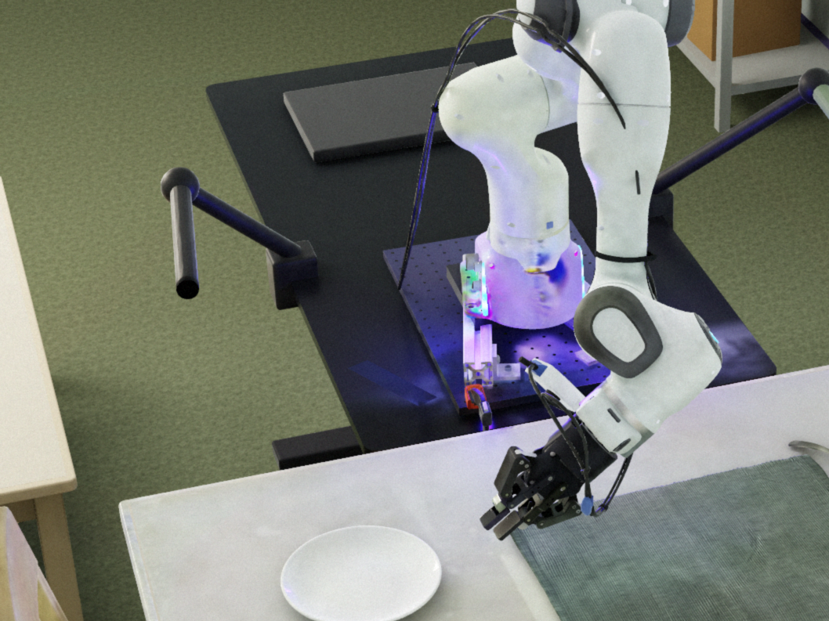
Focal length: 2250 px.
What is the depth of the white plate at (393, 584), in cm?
275.3
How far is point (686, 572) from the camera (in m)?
2.770
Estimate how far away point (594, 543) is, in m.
2.822
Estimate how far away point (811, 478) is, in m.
2.923
